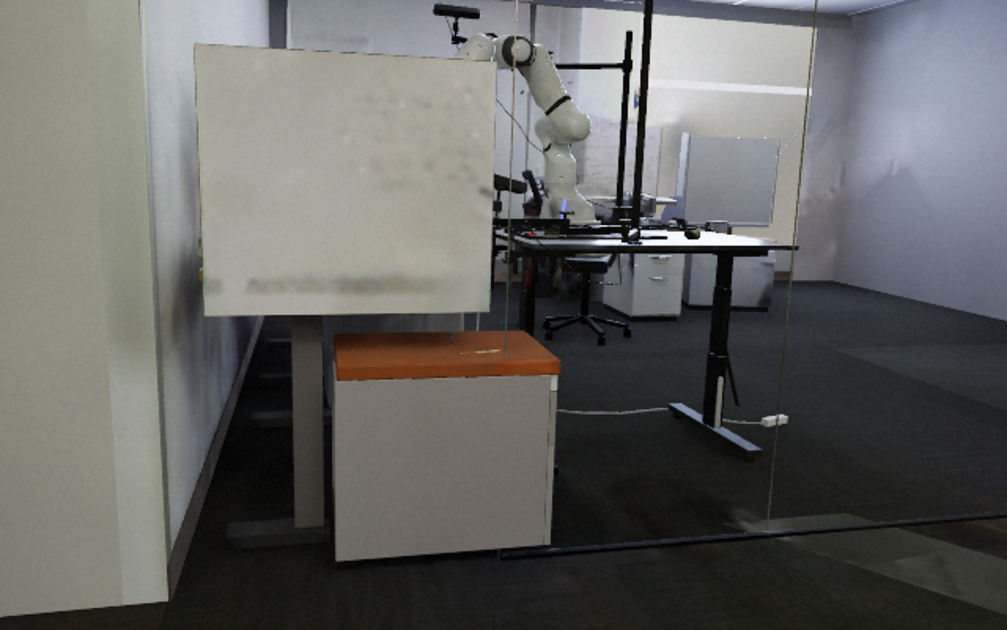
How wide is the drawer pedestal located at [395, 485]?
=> I'd estimate 0.58 meters.
